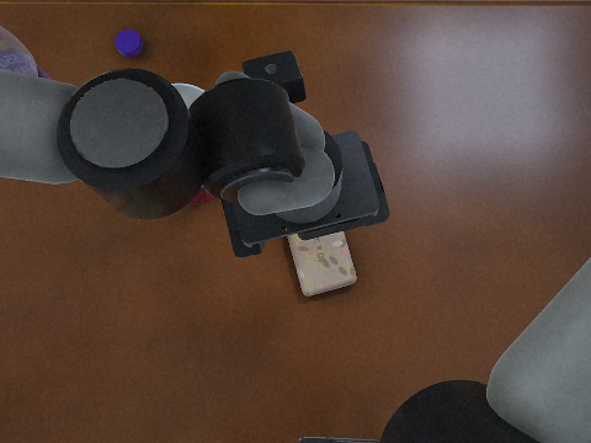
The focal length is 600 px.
> From this vantage point, how far off is pixel [547, 421], in cm?
20.6 centimeters
> From this vantage point, how far off is pixel [466, 414], in cm?
22.3 centimeters
> From this vantage point, how far off is pixel [259, 219], in cm?
43.0 centimeters
> From this vantage point, how far off is pixel [582, 271], in cm?
22.9 centimeters
